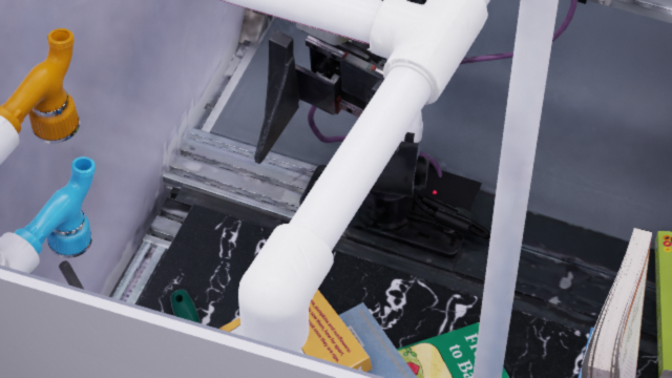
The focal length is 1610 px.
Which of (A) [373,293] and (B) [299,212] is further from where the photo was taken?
(A) [373,293]

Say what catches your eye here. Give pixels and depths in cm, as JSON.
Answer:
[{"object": "white pipe stand", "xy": [420, 45], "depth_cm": 86.2}, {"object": "book", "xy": [621, 310], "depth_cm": 112.9}]

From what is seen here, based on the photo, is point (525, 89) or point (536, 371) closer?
point (525, 89)

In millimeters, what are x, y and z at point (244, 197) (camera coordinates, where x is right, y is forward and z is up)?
(-112, 1964, -11)

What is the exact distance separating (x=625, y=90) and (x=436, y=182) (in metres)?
0.30

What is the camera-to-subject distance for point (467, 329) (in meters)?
1.82

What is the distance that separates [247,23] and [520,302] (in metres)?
0.54

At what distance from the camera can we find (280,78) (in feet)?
4.78

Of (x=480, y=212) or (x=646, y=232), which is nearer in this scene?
(x=646, y=232)

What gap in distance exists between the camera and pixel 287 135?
2025 millimetres

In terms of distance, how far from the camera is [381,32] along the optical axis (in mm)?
878

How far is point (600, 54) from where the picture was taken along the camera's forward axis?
2.13 m

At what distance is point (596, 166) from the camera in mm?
2007

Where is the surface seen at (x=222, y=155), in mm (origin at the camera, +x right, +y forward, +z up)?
(-142, 2005, 41)

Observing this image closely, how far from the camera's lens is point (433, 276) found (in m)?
1.90

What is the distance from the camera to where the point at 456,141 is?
2.03 meters

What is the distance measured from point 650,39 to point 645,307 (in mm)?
438

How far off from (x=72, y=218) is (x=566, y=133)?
848 mm
